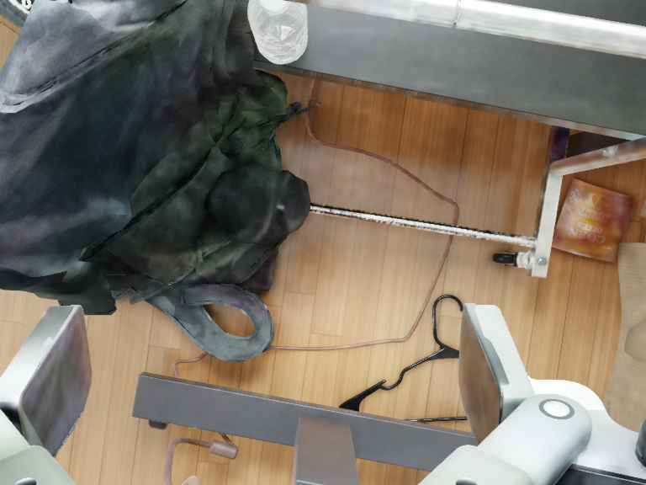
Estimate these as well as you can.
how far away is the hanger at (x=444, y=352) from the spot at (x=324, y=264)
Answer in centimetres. approx 27 centimetres
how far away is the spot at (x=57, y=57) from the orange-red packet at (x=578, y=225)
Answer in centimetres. approx 101 centimetres
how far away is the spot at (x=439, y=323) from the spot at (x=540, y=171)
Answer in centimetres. approx 33 centimetres
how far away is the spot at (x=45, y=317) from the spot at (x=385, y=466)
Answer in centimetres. approx 129 centimetres
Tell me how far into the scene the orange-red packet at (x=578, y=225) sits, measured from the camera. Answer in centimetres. I'd estimate 135 centimetres.
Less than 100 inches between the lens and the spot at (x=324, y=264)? yes
